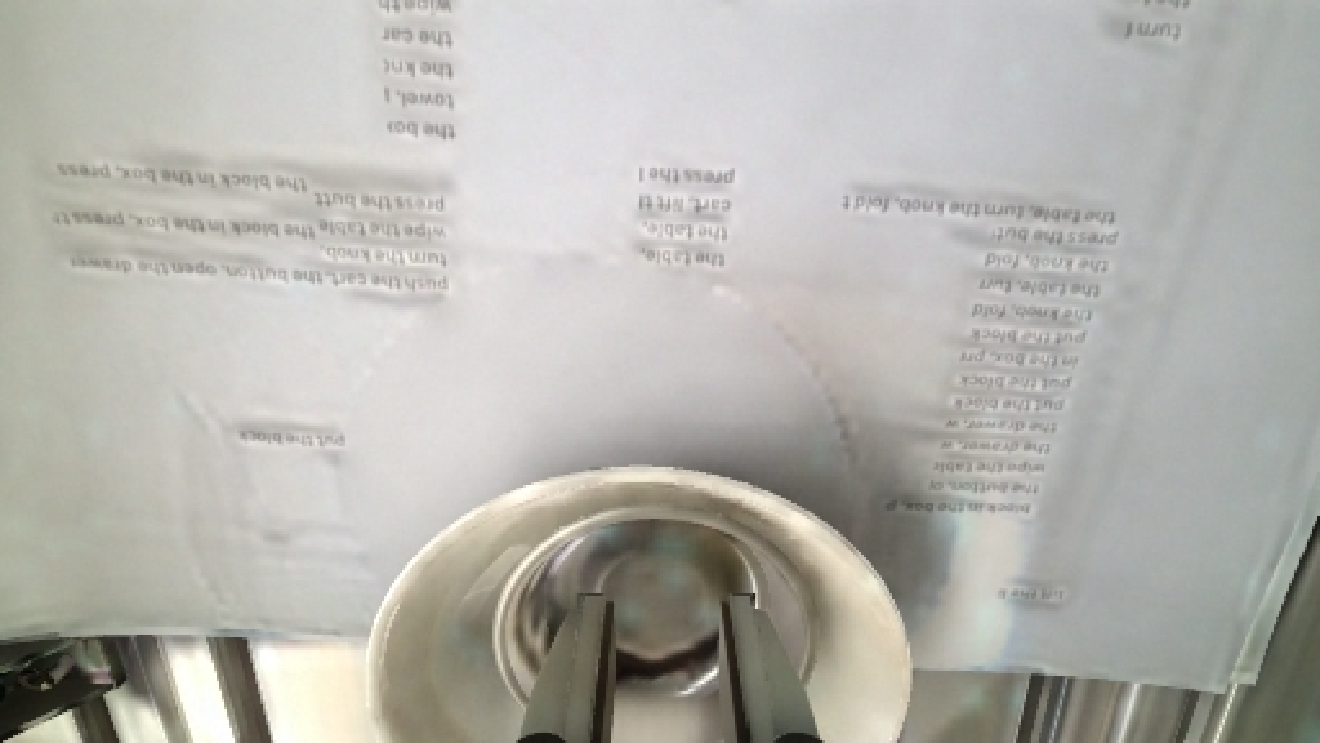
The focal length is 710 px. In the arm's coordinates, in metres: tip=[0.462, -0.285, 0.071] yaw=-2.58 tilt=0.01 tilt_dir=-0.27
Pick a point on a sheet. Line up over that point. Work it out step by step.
Sheet: pixel (1259, 643)
Where the gripper would land: (666, 583)
Error right in the picture ~ 0.139 m
Error up in the picture ~ -0.020 m
Picture right, in the arm's axes = (cos(yaw), sin(yaw)) = (cos(-2.58), sin(-2.58)) = (-0.846, -0.533)
Picture up, in the arm's axes = (-sin(yaw), cos(yaw)) = (0.533, -0.846)
Move = error right * picture right + error up * picture up = 0.139 * (-0.846, -0.533) + (-0.020) * (0.533, -0.846) = (-0.128, -0.057) m
Goal = tip + move = (0.462, -0.285) + (-0.128, -0.057) = (0.334, -0.342) m
Distance to move = sqrt((-0.128)**2 + (-0.057)**2) = 0.140 m
Lined up before the move (within 0.02 m)? 0.140 >= 0.02, so no
